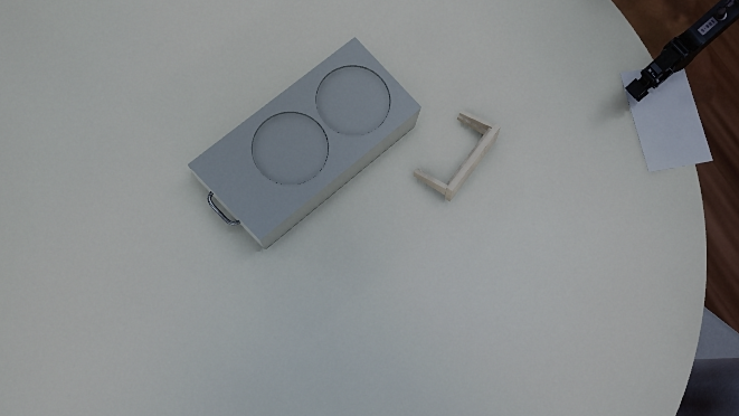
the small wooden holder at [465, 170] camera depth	0.833 m
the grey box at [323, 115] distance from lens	0.818 m
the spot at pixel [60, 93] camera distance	0.874 m
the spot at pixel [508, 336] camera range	0.835 m
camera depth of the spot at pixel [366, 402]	0.809 m
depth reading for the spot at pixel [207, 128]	0.874 m
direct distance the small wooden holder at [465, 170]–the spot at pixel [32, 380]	0.553 m
